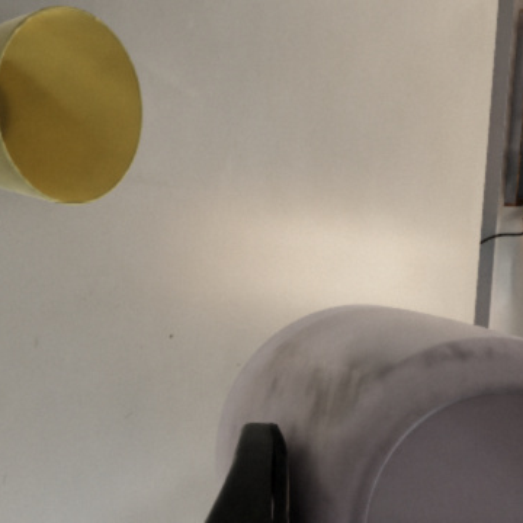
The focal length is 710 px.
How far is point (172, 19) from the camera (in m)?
0.434
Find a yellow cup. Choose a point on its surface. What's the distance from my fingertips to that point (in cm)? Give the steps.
Where the fingertips would meet: pixel (450, 471), depth ≈ 12.0 cm
Yellow cup: pixel (64, 71), depth ≈ 31.8 cm
Forward = object depth − fingertip depth = 31.8 − 12.0 = 19.8 cm
Right of the fingertips ≈ -11.2 cm
Down from the fingertips ≈ -12.1 cm
Straight-line distance = √(forward² + right² + down²) = √(19.8² + (-11.2)² + (-12.1)²) = 25.8 cm
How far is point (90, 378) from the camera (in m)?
0.412
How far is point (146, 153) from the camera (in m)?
0.429
